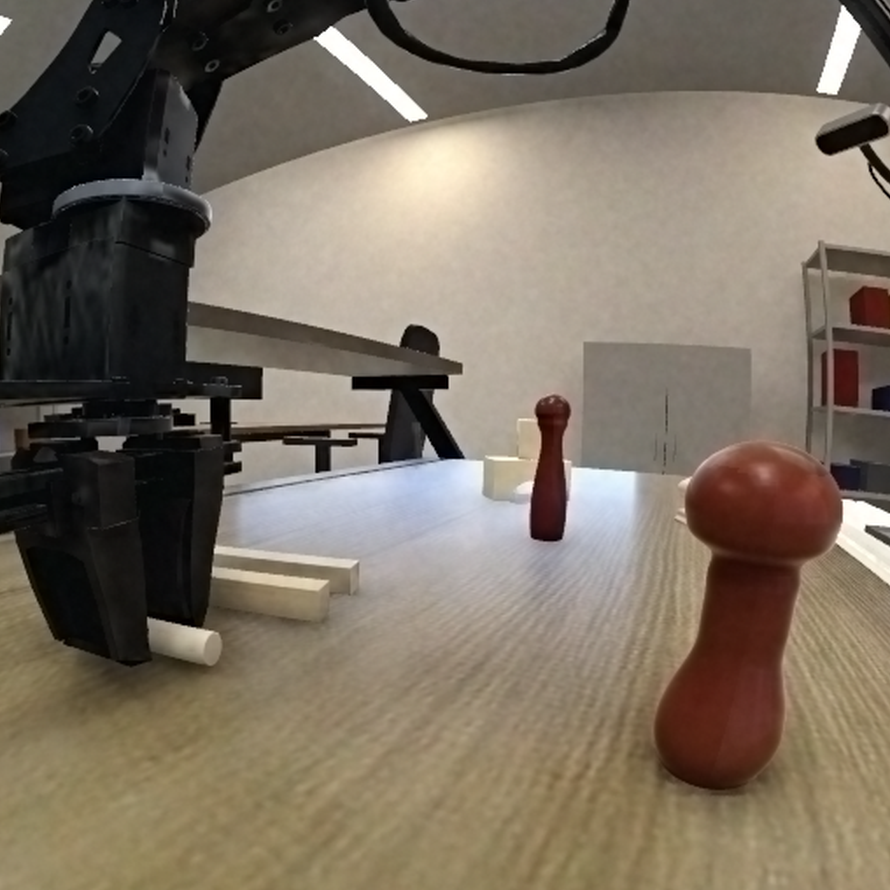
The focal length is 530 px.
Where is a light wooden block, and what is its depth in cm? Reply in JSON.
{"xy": [501, 475], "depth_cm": 36.7}
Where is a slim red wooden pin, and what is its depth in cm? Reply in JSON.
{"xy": [545, 480], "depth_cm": 24.6}
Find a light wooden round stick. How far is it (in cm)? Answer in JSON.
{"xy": [190, 638], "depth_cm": 11.7}
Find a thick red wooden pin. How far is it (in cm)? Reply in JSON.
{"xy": [780, 486], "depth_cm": 5.8}
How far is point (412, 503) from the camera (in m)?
0.357
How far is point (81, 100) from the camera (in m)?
0.083
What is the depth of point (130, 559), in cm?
10.5
